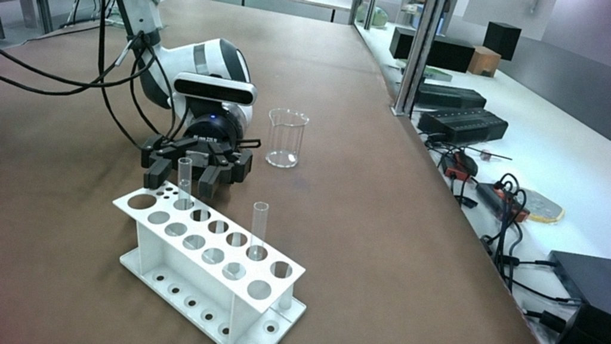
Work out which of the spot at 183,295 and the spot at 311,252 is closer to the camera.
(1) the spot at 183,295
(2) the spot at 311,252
(1)
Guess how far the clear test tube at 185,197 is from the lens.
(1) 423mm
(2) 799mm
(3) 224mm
(1)
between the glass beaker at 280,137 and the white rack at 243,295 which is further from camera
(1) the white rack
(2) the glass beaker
(2)
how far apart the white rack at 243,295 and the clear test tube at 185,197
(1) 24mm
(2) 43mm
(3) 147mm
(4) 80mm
(3)
